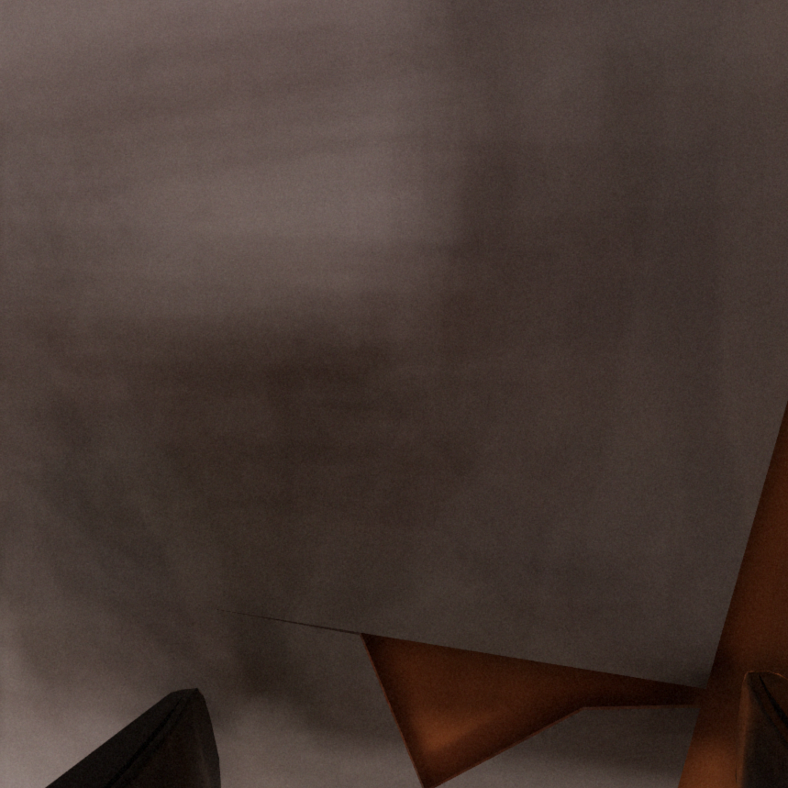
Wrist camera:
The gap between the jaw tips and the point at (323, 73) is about seven centimetres.
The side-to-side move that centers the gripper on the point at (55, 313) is four centimetres left.
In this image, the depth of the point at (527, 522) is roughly nine centimetres.
